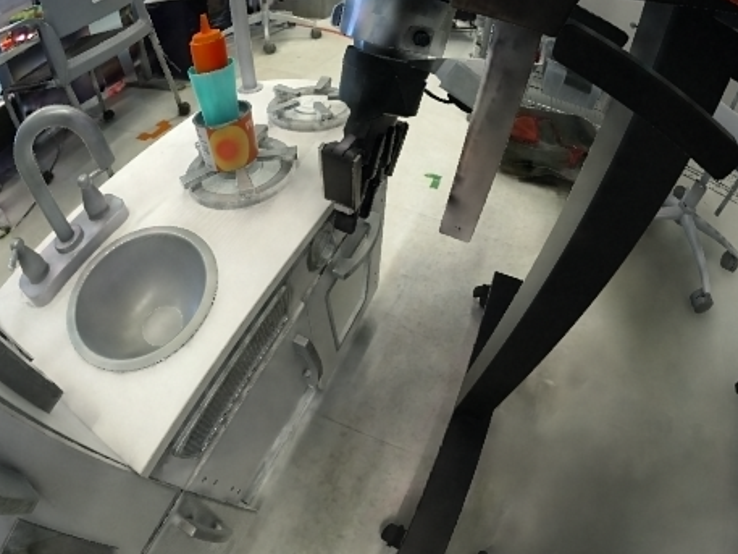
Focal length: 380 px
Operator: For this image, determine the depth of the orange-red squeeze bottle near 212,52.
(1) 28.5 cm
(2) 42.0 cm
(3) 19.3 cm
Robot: (1)
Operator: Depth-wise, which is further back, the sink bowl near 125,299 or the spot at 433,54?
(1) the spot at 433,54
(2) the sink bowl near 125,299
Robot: (2)
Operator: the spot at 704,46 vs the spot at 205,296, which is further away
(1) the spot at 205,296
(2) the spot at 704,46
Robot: (1)
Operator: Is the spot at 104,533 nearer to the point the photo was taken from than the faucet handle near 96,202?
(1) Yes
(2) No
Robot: (1)
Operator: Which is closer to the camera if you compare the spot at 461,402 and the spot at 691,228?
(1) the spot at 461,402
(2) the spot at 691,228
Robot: (1)
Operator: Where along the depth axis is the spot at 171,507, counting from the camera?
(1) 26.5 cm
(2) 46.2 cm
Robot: (1)
